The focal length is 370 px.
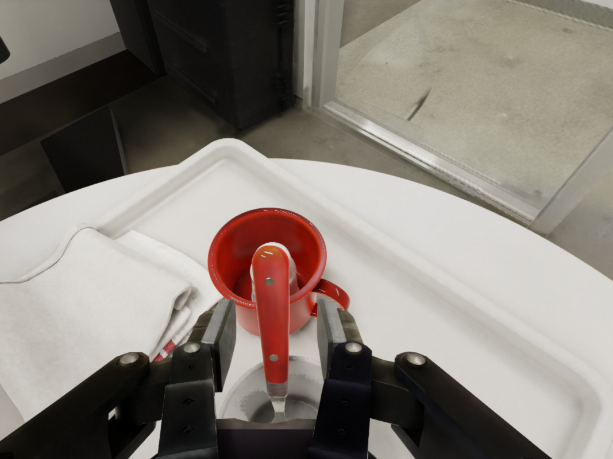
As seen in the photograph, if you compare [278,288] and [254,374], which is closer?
[278,288]

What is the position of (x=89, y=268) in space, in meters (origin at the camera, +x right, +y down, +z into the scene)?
(-0.198, 0.036, 0.324)

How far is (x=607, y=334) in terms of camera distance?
1.125ft

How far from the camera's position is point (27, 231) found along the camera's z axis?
1.287ft

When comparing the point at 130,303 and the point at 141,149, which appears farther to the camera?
the point at 141,149

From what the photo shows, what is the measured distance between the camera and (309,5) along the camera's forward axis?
1.36m

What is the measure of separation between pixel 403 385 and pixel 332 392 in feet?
0.10

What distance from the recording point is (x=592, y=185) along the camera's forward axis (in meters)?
1.09

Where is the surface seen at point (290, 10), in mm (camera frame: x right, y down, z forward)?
(-60, -832, 1389)

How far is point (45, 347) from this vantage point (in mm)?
266

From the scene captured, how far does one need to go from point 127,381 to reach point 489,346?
0.31 m

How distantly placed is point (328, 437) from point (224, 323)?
0.224 feet

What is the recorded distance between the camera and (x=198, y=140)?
1.59 m

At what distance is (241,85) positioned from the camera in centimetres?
144.5

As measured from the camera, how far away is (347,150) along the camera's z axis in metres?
1.57

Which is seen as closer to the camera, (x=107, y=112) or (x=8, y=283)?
(x=8, y=283)

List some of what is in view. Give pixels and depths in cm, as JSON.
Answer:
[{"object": "red handled utensil", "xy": [270, 283], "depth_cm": 17.8}]

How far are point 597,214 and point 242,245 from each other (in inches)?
60.62
